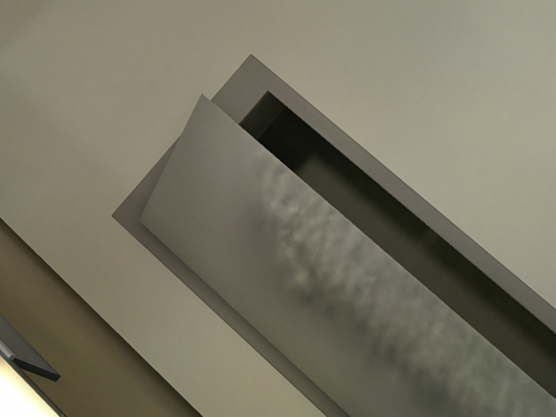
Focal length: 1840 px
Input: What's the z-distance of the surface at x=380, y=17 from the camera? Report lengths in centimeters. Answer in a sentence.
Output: It's about 111.7 centimetres away.
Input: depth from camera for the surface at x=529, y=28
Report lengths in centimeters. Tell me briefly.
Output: Roughly 108.3 centimetres from the viewpoint.
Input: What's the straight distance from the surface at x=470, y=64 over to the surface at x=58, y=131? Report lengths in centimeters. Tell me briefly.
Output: Roughly 27.0 centimetres in a straight line.
